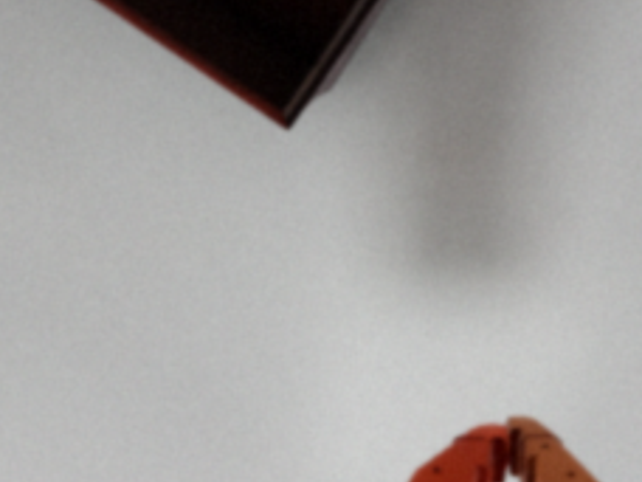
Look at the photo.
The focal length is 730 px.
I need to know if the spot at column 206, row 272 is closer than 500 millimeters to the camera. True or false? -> true
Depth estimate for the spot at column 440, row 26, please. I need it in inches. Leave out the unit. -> 7.2
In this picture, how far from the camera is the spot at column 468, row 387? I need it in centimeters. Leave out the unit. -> 21.9
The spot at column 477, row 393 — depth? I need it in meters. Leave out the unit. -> 0.219
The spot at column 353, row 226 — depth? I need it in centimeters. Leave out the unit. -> 20.4
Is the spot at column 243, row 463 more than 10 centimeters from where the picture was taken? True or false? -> true
